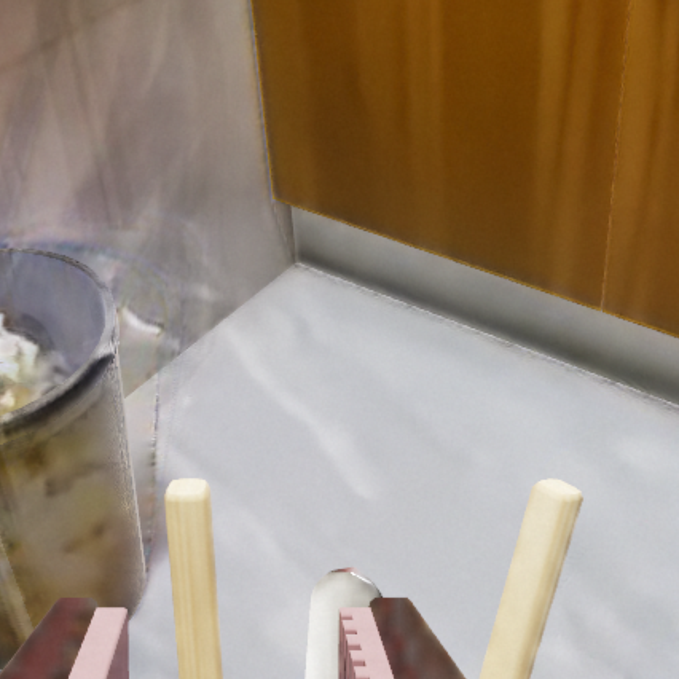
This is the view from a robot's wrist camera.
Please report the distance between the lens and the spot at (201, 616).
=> 0.177 m.
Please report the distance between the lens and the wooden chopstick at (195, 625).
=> 0.178 m.
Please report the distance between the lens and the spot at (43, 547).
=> 0.970 m.
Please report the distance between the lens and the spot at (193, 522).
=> 0.172 m.
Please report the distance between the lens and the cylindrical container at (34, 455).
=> 0.907 m.
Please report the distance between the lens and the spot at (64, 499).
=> 0.954 m.
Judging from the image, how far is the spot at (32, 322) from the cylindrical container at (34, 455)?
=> 0.208 m.
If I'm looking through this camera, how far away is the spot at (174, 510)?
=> 0.172 m.
